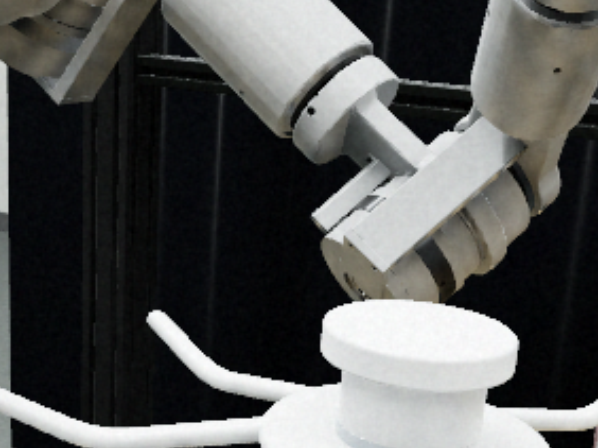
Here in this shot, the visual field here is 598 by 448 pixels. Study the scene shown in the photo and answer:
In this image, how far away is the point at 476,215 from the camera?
729mm

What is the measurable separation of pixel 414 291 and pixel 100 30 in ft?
1.069

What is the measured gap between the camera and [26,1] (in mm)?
784

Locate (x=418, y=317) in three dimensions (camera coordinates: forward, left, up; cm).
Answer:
(14.9, -1.6, -1.2)

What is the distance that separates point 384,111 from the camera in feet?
2.496

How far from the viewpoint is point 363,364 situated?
13.6cm

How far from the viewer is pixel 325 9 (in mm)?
782

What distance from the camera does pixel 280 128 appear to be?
2.591ft

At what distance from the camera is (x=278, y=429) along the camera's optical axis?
5.75 inches

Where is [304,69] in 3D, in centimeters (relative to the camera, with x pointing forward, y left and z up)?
(76.0, -0.3, 10.4)

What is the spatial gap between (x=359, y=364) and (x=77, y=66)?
2.539 ft

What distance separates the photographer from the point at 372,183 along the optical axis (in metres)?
0.774

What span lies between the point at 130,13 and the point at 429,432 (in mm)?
765

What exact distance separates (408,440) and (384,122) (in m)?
0.628

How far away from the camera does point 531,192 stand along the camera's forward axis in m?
0.764

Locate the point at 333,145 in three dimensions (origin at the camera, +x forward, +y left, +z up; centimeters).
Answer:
(79.3, -2.5, 5.5)
